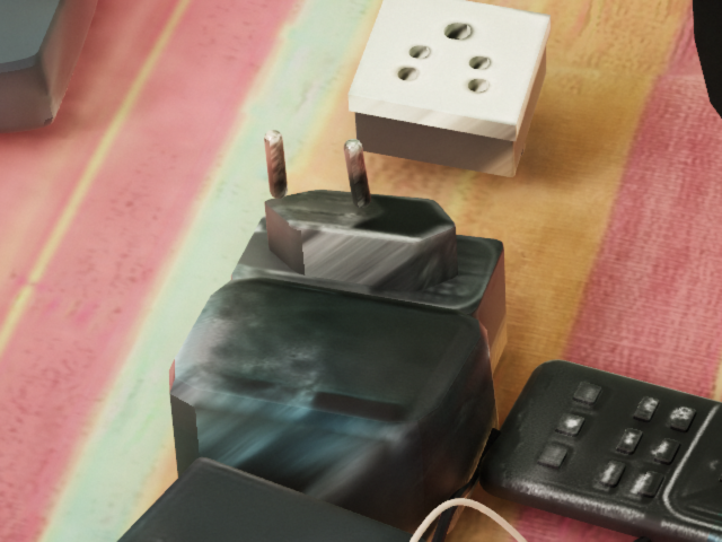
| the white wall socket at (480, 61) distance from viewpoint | 30.5 in |
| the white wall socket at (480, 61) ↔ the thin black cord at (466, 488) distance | 5.6 in |
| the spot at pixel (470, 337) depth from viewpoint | 26.5 in |
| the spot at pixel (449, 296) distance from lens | 27.4 in |
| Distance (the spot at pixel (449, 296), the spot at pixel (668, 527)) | 3.1 in |
